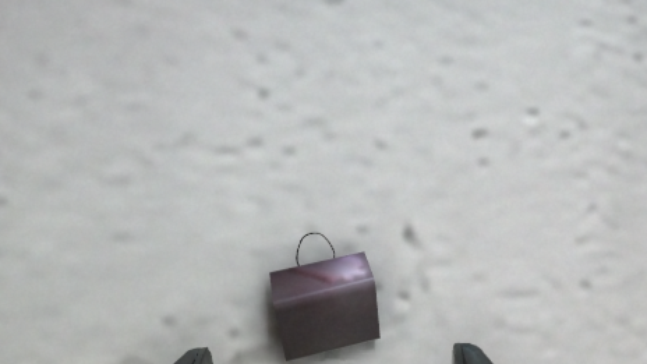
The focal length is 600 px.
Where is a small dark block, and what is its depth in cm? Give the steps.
Pixel: (313, 297)
Edges: (273, 302), (375, 280)
Size in pixels = √((375 - 273)² + (302 - 280)²) = 104 px
Actual size ≈ 1.9 cm
Distance = focal length × actual size / size in pixels = 600 × 1.9 / 104 = 11.0 cm
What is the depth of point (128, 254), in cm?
11.6
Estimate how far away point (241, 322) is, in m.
0.119
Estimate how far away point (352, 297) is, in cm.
11.2
